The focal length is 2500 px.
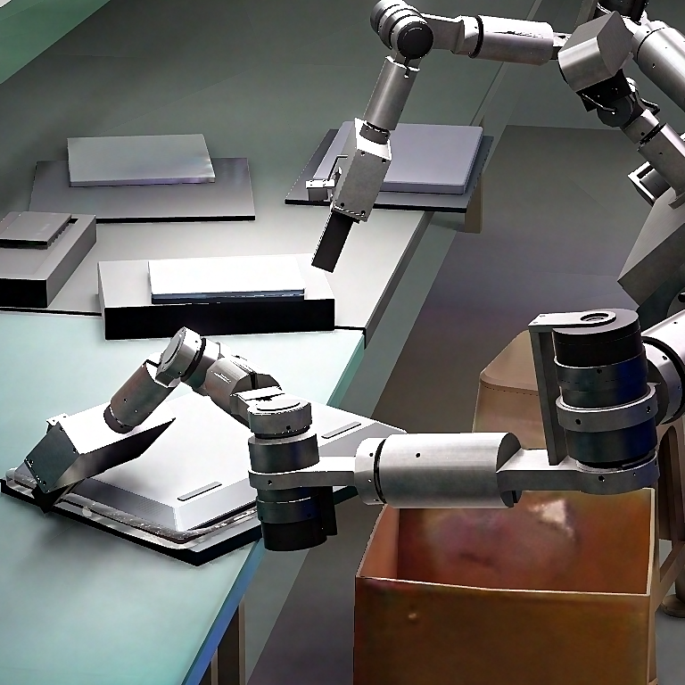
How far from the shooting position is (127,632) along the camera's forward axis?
8.113ft

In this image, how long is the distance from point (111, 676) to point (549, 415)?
1.731 ft

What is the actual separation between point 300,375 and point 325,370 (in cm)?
3.7

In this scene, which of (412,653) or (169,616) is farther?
(412,653)

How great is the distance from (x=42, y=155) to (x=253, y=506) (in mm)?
1588

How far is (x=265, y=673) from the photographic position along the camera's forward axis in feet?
13.21

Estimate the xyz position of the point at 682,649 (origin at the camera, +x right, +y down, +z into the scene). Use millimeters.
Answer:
(559, 505, 4110)

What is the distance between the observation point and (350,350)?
325.9 centimetres

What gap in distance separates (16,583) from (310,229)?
4.236ft

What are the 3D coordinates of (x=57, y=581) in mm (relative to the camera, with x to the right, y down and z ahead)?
(-295, 247, 2586)

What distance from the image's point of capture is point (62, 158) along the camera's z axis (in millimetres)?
4147

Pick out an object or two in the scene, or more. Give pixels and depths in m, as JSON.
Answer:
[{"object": "thin grey slab", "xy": [46, 224], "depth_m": 3.633}, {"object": "dark grey mat", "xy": [117, 202], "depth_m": 3.874}, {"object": "white panel", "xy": [286, 278], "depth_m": 3.340}, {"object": "light grey slab", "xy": [196, 167], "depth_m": 4.028}]

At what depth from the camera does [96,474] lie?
2702 millimetres

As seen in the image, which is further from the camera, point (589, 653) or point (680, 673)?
point (680, 673)

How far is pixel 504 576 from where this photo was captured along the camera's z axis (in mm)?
3609

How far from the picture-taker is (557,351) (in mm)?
2123

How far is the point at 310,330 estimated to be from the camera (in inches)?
130.86

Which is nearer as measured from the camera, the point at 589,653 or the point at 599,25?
the point at 599,25
